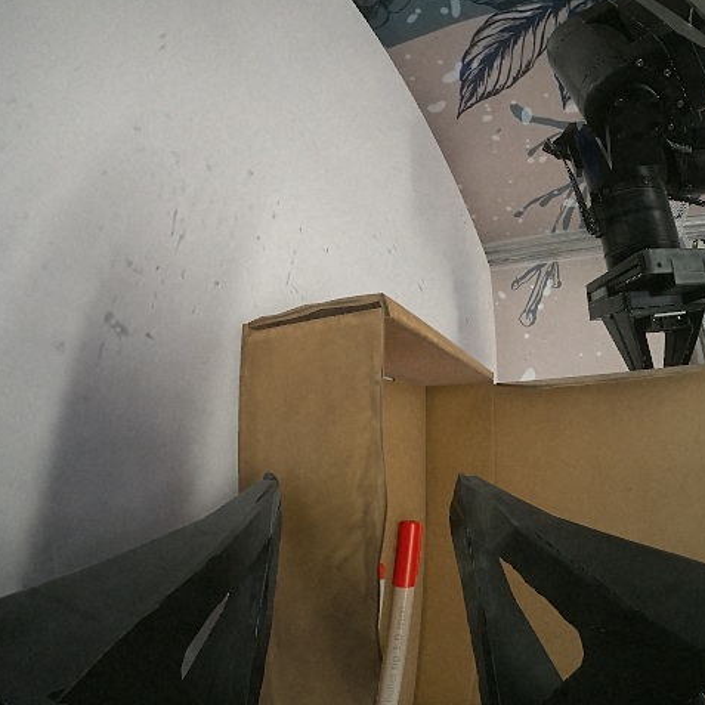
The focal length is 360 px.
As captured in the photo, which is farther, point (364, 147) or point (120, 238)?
point (364, 147)

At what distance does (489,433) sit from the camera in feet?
0.691

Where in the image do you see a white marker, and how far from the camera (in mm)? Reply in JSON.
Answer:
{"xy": [389, 695], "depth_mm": 140}

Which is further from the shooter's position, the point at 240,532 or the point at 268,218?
the point at 268,218

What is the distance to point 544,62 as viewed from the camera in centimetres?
32.0

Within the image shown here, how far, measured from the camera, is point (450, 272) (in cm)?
35.1

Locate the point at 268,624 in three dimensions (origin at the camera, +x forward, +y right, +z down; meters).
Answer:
(0.061, -0.018, 0.059)

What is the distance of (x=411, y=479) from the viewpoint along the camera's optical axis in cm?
20.7

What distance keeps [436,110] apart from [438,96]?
0.023 meters

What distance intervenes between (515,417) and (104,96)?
0.811ft

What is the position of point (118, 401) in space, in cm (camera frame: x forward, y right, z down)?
(7.2, -5.5, 1.1)

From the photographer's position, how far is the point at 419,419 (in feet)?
0.738

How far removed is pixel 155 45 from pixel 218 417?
0.426 ft

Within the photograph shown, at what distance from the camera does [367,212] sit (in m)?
0.199

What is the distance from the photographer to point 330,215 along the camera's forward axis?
0.536 ft

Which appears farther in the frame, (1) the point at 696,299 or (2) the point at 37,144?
(1) the point at 696,299

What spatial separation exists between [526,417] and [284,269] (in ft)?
0.545

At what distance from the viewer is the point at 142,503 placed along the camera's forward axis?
73 mm
